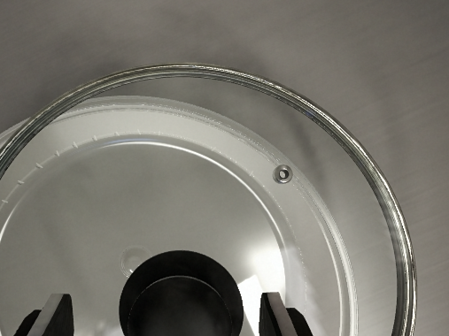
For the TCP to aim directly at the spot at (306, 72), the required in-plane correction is 3.6 inches right and 3.3 inches up.
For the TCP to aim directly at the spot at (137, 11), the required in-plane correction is 1.0 inches left and 4.8 inches up.
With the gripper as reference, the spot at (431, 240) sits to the right.
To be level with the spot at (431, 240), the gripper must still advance 4.7 inches.
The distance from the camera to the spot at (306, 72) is 11.4 inches.
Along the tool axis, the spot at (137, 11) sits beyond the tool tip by 6.4 inches.
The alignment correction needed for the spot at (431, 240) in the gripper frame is 7.0 inches right and 1.1 inches down.
